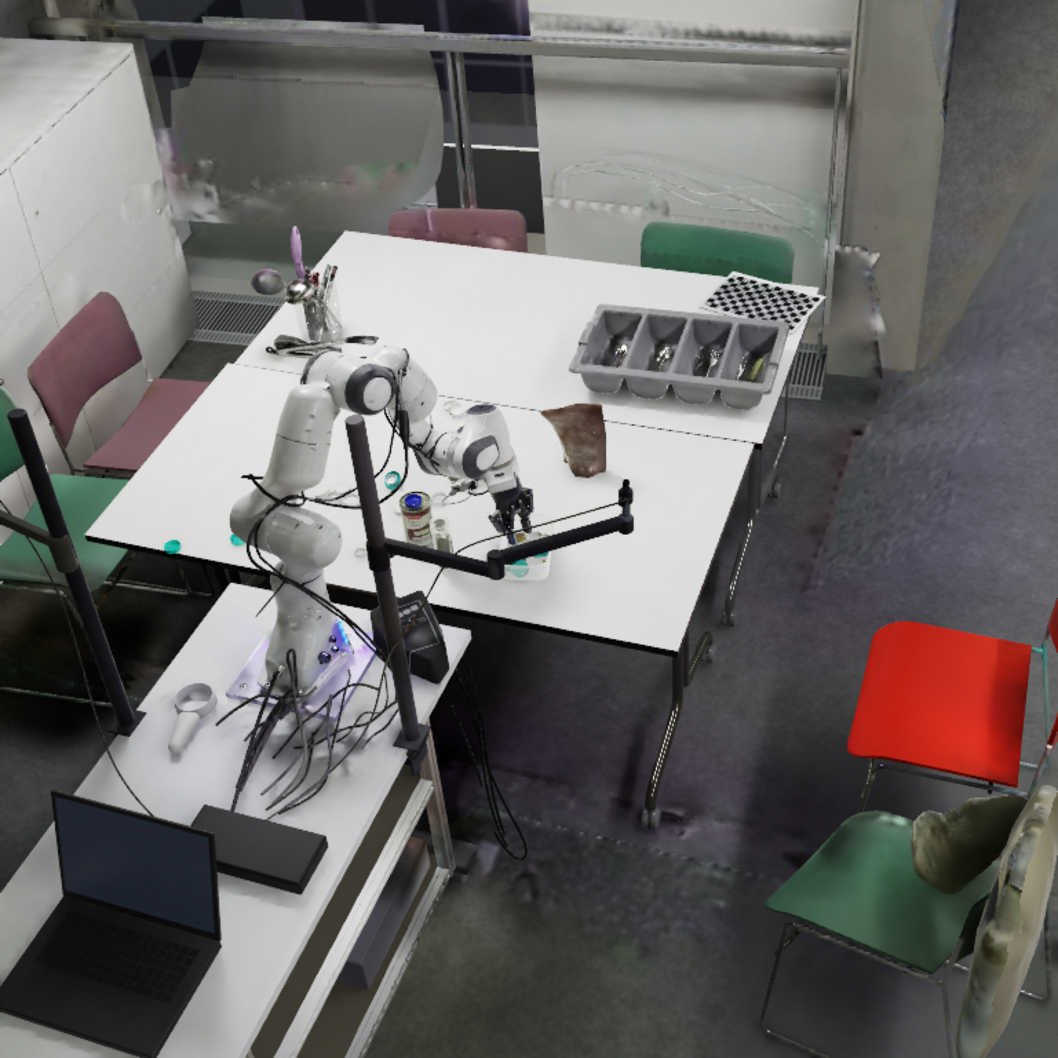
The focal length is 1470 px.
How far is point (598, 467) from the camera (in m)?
3.633
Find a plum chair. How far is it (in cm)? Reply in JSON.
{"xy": [88, 346], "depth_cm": 436.1}
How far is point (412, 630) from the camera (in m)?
3.156
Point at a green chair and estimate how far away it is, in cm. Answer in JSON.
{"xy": [885, 889], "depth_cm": 300.3}
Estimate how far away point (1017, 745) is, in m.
3.296
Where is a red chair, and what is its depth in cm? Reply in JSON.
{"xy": [919, 701], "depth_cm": 340.1}
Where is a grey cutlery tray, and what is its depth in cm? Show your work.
Location: (641, 367)
Edges: (578, 347), (778, 367)
Apparent size = √((778 − 578)² + (367 − 347)²) = 201 px
Real size ≈ 52.7 cm
Distance from the camera = focal length × real size / apparent size = 1470 × 52.7 / 201 = 385.4 cm
